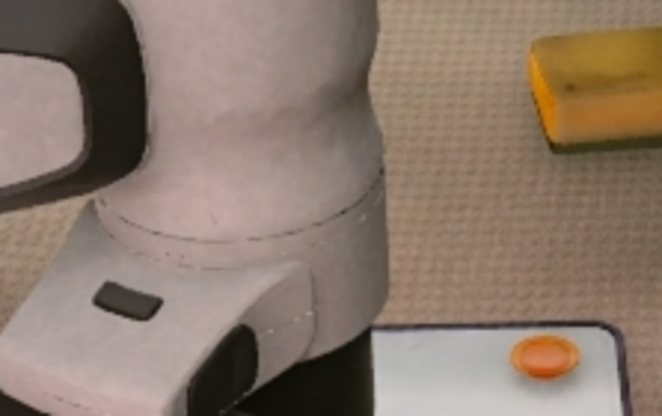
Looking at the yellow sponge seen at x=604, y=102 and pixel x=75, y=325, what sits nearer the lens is pixel x=75, y=325.
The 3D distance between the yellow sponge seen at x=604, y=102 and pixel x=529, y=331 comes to 16.6 centimeters.
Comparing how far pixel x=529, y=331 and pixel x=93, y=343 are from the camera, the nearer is pixel x=93, y=343.
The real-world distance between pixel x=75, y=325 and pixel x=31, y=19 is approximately 9.8 centimeters.
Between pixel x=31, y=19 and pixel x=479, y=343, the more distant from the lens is pixel x=479, y=343.
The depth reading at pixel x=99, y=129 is 69.5 centimeters.
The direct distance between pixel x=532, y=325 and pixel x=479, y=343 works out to 2.6 centimeters.
